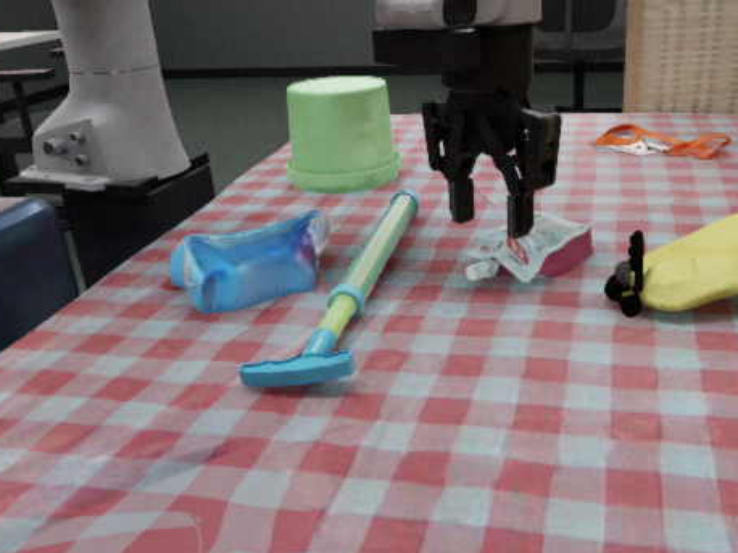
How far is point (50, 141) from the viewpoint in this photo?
107.8 cm

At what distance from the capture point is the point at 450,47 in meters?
0.54

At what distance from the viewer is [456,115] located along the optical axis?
641 millimetres

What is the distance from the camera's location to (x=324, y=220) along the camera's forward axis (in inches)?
30.14

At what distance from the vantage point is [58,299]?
38.62 inches

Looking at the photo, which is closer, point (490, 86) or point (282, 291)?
point (490, 86)

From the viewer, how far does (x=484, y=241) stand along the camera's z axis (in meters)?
0.73

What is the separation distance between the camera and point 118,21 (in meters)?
1.02

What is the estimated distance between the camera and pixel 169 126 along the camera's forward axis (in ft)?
3.63

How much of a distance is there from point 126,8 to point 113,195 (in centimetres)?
23.2

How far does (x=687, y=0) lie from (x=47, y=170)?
3.241 ft

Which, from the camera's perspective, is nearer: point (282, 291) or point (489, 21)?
point (489, 21)

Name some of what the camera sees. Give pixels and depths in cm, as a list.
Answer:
- blue pack [240, 260]: 70.1 cm
- drink pouch [543, 252]: 68.8 cm
- green bucket [340, 116]: 95.8 cm
- orange neck ribbon [704, 150]: 103.7 cm
- water pump [402, 203]: 84.2 cm

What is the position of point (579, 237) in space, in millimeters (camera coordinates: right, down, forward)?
(195, -36, 711)

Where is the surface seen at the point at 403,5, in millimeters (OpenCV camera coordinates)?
(25, -190, 555)

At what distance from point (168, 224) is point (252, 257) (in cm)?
42.7

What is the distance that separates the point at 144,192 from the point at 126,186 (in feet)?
0.07

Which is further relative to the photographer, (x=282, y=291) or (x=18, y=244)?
(x=18, y=244)
